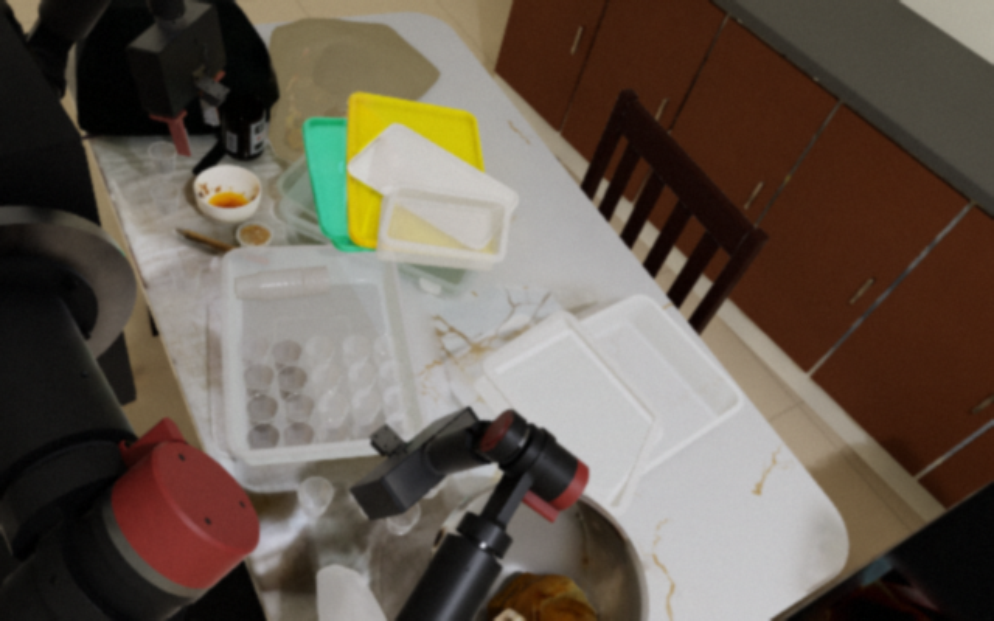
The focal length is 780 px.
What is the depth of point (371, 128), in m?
1.34
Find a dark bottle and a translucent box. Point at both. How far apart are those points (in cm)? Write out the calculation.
Dark bottle: at (246, 146), depth ≈ 134.2 cm
Translucent box: at (476, 219), depth ≈ 125.1 cm
Offset in the image plane ≈ 42.2 cm
Depth offset = 134.2 − 125.1 = 9.1 cm
Total distance = √(offset in the image plane² + depth offset²) = √(42.2² + 9.1²) = 43.2 cm
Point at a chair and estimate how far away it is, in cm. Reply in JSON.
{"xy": [710, 216], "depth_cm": 139.6}
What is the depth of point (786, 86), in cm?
206.4
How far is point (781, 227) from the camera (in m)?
2.23
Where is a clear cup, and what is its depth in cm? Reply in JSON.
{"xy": [269, 435], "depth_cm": 103.5}
